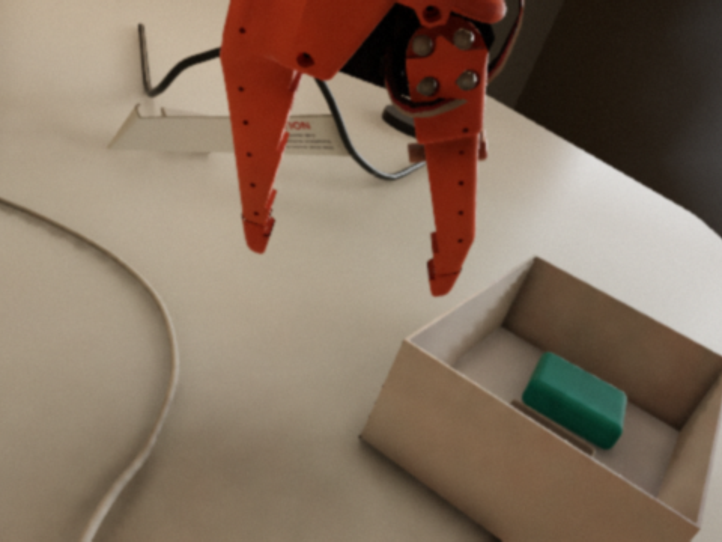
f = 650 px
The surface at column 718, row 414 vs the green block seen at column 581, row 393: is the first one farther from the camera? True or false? false
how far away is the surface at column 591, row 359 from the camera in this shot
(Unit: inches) 14.5
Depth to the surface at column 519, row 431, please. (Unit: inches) 8.9
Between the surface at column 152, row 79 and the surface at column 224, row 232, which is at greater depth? surface at column 152, row 79
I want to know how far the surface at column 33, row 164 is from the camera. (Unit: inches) 14.4
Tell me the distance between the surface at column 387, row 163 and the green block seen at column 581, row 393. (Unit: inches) 13.3
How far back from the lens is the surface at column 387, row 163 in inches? 23.8
